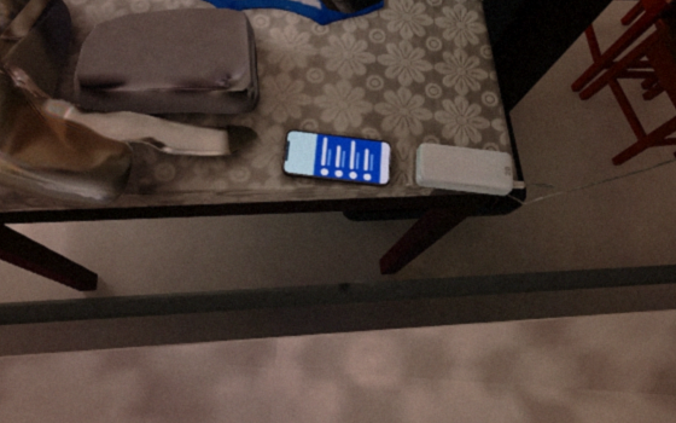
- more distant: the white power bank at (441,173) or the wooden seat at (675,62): the wooden seat
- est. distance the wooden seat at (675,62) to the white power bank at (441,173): 1214 mm
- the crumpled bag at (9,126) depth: 576 mm
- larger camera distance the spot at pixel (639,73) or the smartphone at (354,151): the spot at pixel (639,73)
